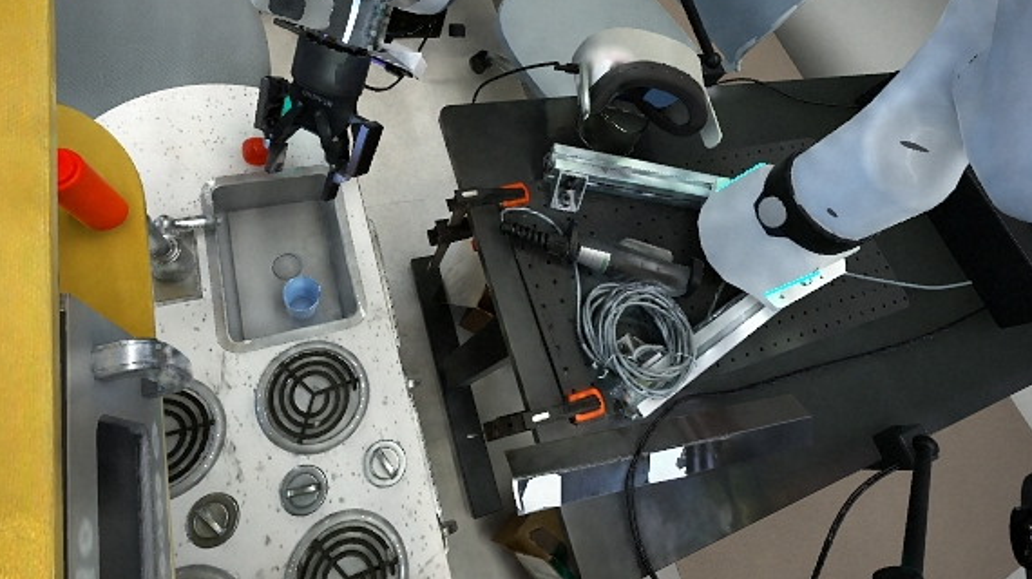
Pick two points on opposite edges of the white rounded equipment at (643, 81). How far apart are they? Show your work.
Physical size ≈ 18.4 cm
Opposite edges: (566, 63), (707, 96)
Size in pixels = √((707 - 566)² + (96 - 63)²) = 145 px
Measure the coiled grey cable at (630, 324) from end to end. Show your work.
Physical size ≈ 14.2 cm
Opposite edges: (594, 287), (685, 379)
Size in pixels = √((685 - 594)² + (379 - 287)²) = 129 px
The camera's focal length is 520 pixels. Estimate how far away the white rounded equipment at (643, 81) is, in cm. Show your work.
Distance from the camera = focal length · physical size / size in pixels = 520 · 18.4 / 145 = 66.0 cm
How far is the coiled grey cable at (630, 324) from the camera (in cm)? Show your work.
Distance from the camera = focal length · physical size / size in pixels = 520 · 14.2 / 129 = 57.2 cm
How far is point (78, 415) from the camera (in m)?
0.260
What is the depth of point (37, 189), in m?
0.274
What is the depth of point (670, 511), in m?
0.575
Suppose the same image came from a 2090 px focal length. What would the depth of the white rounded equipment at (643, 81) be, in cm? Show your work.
Distance from the camera = focal length · physical size / size in pixels = 2090 · 18.4 / 145 = 265.2 cm
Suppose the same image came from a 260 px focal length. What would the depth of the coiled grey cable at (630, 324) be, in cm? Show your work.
Distance from the camera = focal length · physical size / size in pixels = 260 · 14.2 / 129 = 28.6 cm
